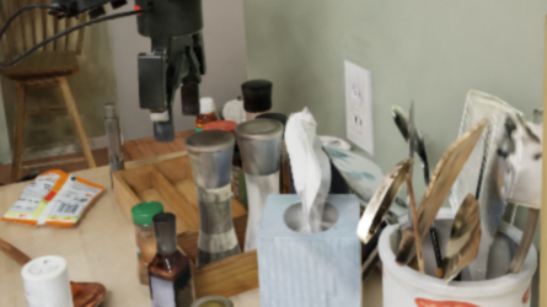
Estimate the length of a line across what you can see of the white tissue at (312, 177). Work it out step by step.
Actual size ~ 13.5 cm
Opposite edges: (299, 113), (322, 220)
Size in pixels = sqrt((322 - 299)**2 + (220 - 113)**2) = 109 px
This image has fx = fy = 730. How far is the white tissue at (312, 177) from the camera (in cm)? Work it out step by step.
Distance = focal length * actual size / size in pixels = 730 * 13.5 / 109 = 90.4 cm
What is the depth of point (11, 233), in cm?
114.3
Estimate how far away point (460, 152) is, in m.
0.617
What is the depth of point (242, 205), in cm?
107.5
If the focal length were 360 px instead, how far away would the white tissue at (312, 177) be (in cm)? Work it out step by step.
Distance = focal length * actual size / size in pixels = 360 * 13.5 / 109 = 44.6 cm
